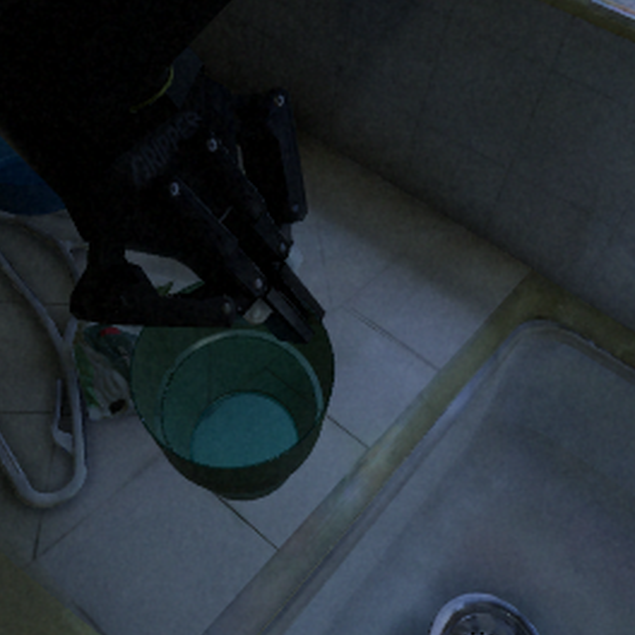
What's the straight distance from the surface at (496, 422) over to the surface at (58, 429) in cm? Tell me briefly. Just about 43.6 cm.
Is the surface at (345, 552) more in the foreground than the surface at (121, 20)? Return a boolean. false
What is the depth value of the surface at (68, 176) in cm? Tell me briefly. That's 24.6 cm.
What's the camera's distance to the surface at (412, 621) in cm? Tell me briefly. Roughly 66.5 cm.
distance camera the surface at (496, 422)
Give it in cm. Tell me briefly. Estimated at 75.5 cm.
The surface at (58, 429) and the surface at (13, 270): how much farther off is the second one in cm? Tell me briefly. Close to 8.1 cm.
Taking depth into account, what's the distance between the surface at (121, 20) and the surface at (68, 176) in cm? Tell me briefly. I get 10.2 cm.
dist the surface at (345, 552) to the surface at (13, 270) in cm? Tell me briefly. It's about 35.4 cm.
